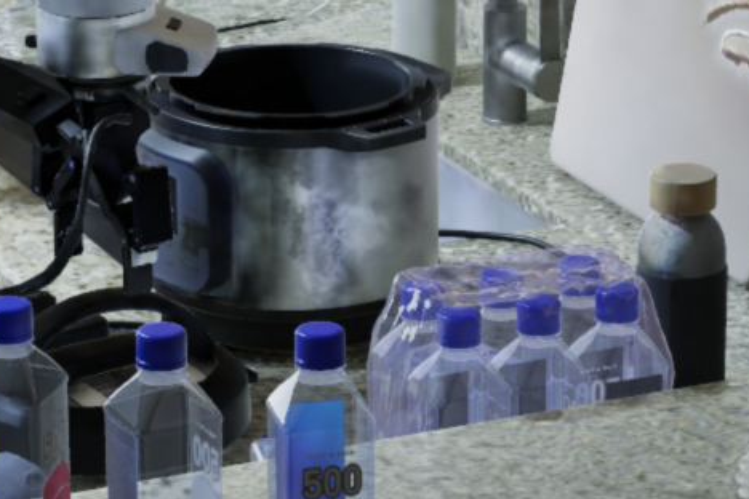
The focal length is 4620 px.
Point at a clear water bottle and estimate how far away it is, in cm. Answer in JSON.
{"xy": [300, 471], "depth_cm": 284.2}
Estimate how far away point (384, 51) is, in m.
3.769
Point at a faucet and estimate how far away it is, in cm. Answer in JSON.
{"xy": [506, 23], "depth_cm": 416.9}
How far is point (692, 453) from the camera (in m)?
3.154
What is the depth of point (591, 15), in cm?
402.5
